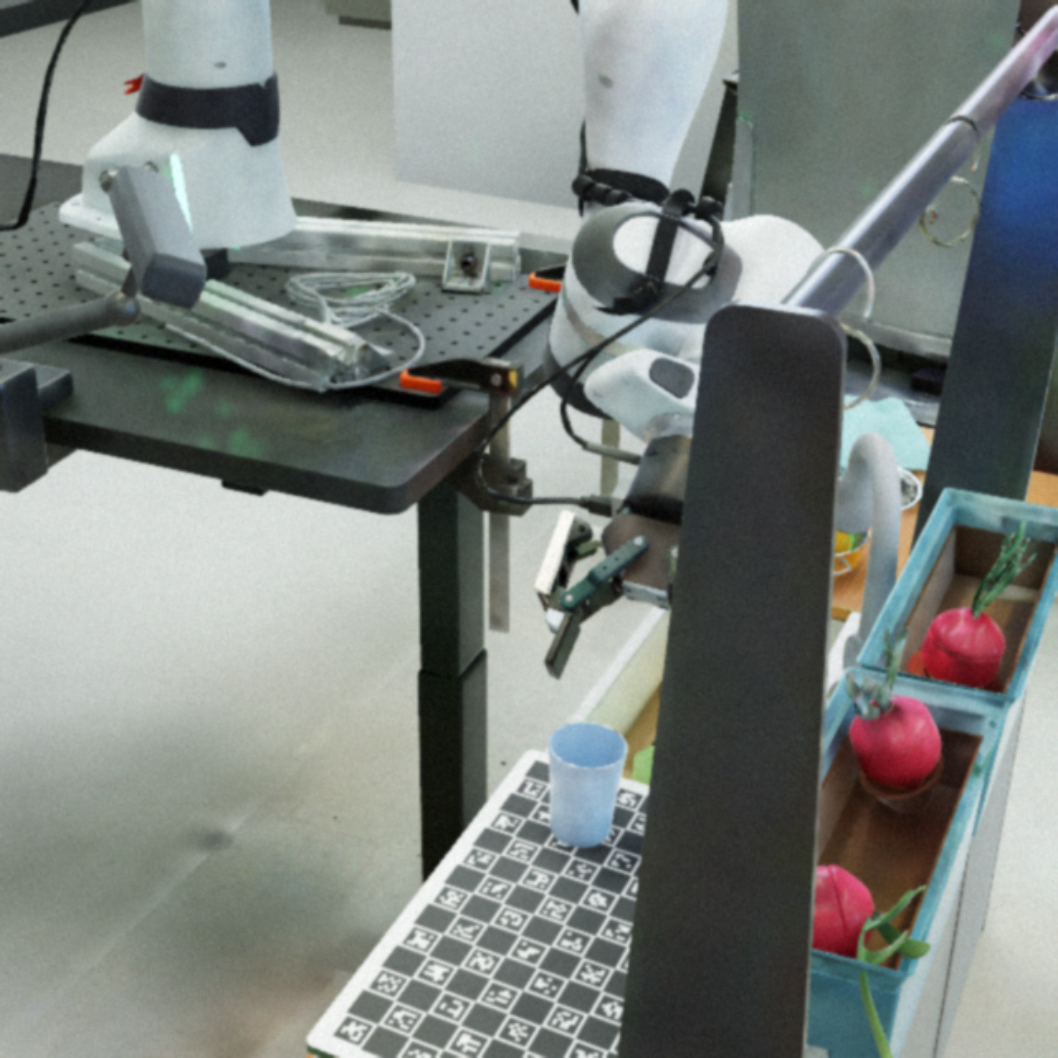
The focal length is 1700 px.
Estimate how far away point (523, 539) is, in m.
2.732
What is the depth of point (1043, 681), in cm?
238.3
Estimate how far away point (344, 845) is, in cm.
203.5
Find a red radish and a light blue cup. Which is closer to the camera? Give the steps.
Red radish: pixel (885, 726), depth ~ 96.2 cm
Light blue cup: pixel (581, 752), depth ~ 107.8 cm
Compare the depths: 96.2 < 107.8
Closer: red radish
